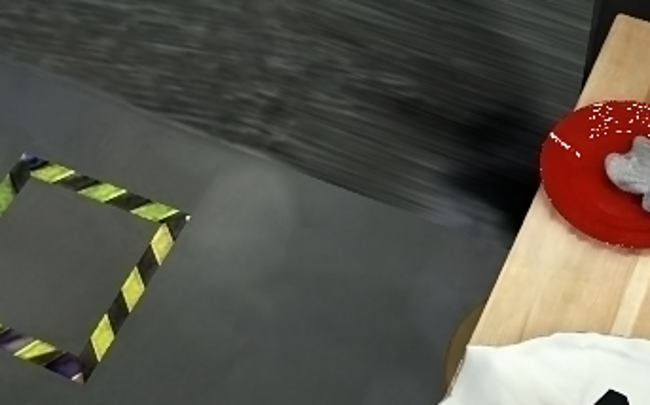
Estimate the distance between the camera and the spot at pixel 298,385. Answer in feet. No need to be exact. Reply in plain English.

Depth: 9 ft.

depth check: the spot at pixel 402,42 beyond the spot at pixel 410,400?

yes

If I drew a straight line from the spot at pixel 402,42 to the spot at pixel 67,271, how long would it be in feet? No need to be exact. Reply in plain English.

Just about 3 ft.

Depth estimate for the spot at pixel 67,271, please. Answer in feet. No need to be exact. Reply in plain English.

It's roughly 10 ft from the lens.

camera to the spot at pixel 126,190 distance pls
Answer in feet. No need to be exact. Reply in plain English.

I'd say 11 ft.

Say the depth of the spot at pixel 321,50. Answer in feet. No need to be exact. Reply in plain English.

11 ft.

